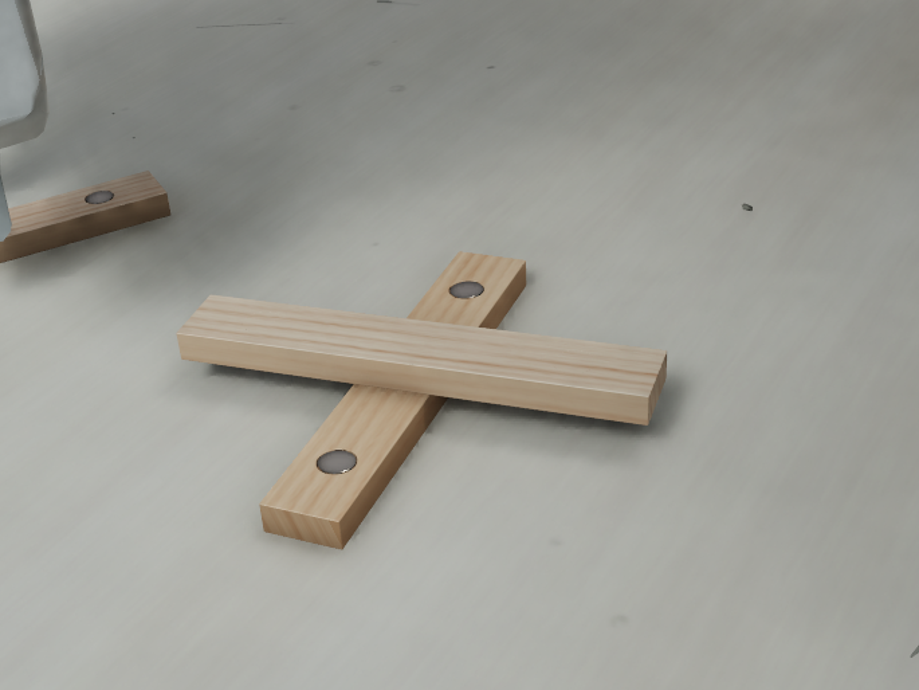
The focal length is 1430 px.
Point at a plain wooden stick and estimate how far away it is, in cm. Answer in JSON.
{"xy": [586, 387], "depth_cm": 28.7}
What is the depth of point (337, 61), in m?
0.487
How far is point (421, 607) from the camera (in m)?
0.261
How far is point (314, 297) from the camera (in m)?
0.358
